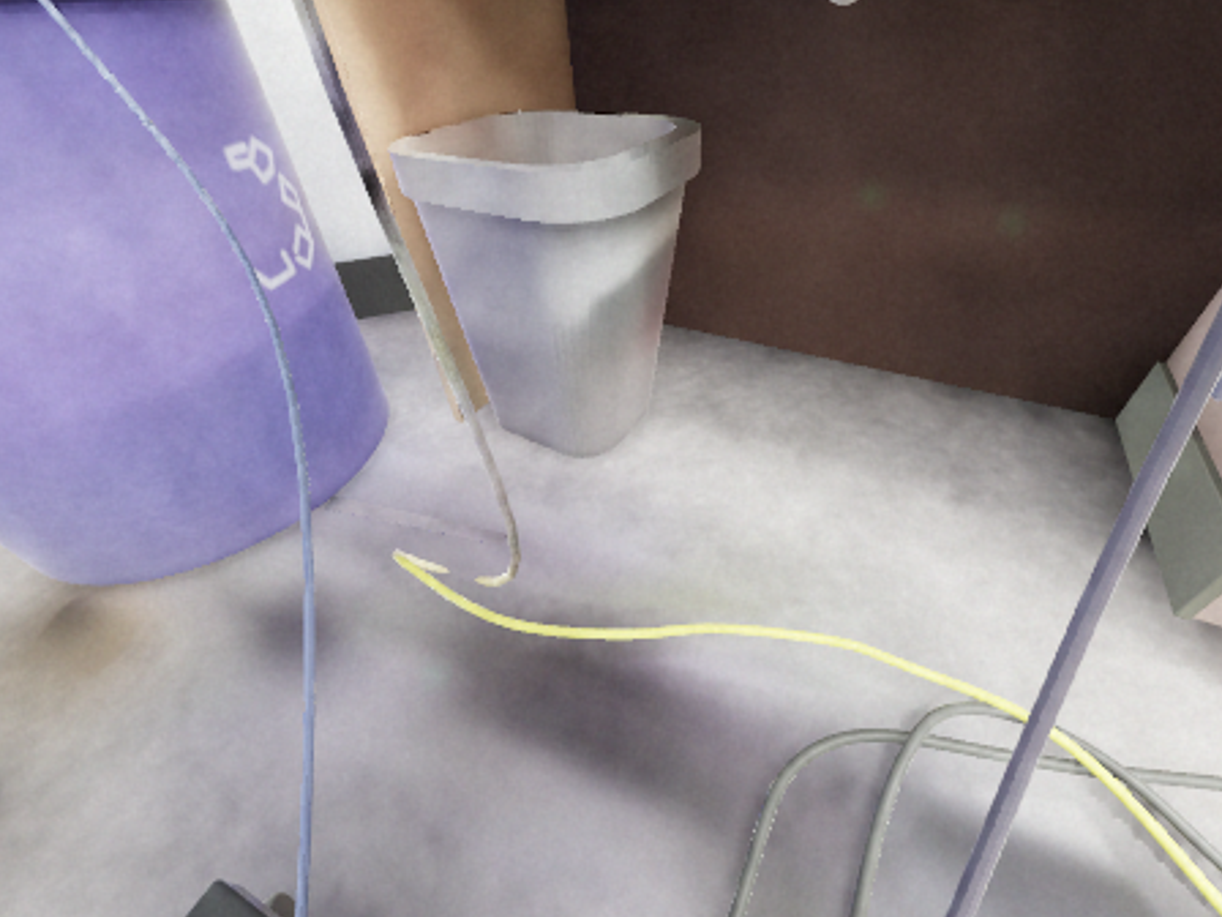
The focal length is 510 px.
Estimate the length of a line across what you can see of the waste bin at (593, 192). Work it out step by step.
True span: about 44.5 cm
Edge pixels: (544, 109), (544, 447)
Span in pixels = 447 - 109 = 338 px
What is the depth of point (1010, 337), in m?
0.73
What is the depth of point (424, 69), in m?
0.57
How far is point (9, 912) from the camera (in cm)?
37.4
